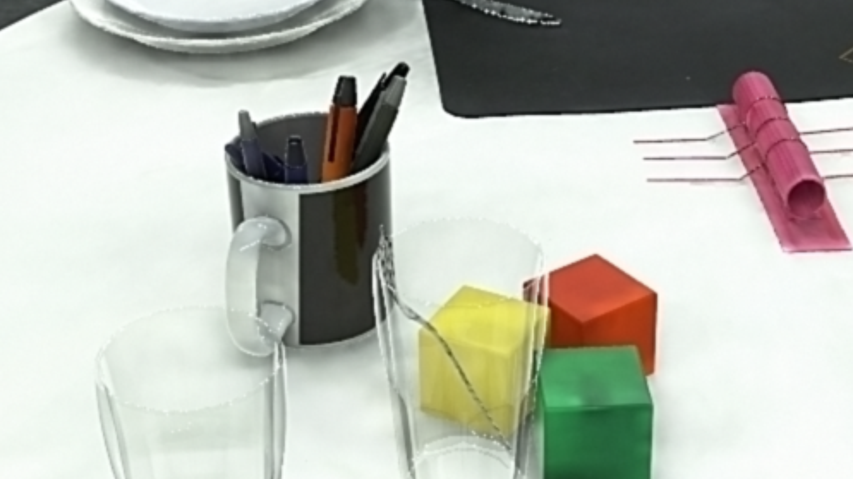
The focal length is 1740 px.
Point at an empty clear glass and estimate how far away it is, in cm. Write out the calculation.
Location: (193, 421)
Edge pixels: (115, 478), (282, 462)
Apparent size = sqrt((282 - 115)^2 + (478 - 462)^2) = 168 px
True size ≈ 6.9 cm
Distance from the camera = focal length * true size / apparent size = 1740 * 6.9 / 168 = 71.5 cm
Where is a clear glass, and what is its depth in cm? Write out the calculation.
Location: (469, 345)
Edge pixels: (384, 369), (538, 369)
Apparent size = 538 - 384 = 154 px
True size ≈ 6.9 cm
Distance from the camera = focal length * true size / apparent size = 1740 * 6.9 / 154 = 78.0 cm
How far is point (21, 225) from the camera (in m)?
1.065
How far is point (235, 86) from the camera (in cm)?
123.6
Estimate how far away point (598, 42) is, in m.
1.279
